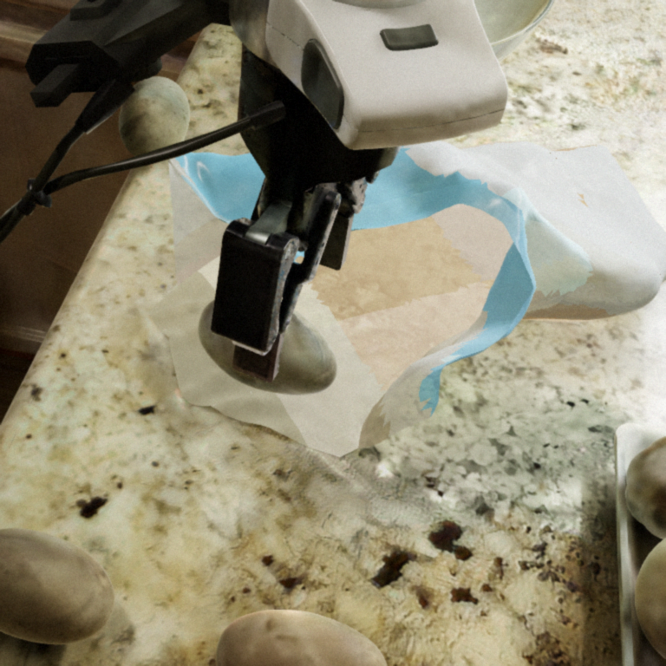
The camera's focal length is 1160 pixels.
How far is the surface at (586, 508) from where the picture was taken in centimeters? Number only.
69.4
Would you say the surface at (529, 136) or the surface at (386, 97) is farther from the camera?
surface at (529, 136)
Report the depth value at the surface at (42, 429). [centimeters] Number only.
68.4
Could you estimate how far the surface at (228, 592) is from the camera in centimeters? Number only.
62.3
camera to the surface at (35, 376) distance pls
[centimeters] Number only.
71.3
